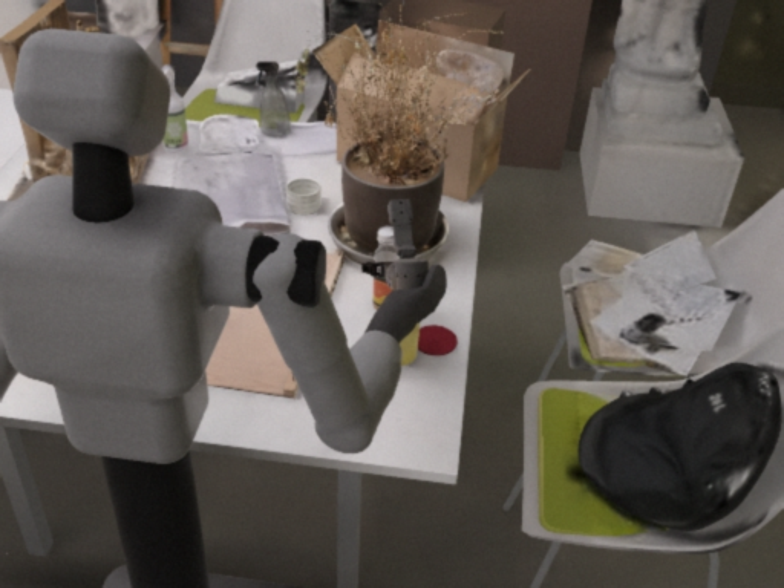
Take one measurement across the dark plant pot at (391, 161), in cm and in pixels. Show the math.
True size ≈ 40.6 cm
Opposite edges: (352, 240), (430, 71)
Size in the image = sqrt((430 - 352)^2 + (240 - 71)^2) = 186 px
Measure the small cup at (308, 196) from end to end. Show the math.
True size ≈ 8.2 cm
Opposite edges: (286, 196), (321, 196)
Size in the image = 321 - 286 = 35 px
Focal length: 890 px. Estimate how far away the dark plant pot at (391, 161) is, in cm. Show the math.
Depth = focal length * true size / size in the image = 890 * 40.6 / 186 = 194.3 cm
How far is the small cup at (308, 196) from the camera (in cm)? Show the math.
Depth = focal length * true size / size in the image = 890 * 8.2 / 35 = 208.5 cm
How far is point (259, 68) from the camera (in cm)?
234.6
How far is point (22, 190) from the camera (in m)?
2.14
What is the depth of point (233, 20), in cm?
327.0
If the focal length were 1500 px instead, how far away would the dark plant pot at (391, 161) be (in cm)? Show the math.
Depth = focal length * true size / size in the image = 1500 * 40.6 / 186 = 327.4 cm
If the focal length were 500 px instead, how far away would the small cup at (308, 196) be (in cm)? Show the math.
Depth = focal length * true size / size in the image = 500 * 8.2 / 35 = 117.1 cm
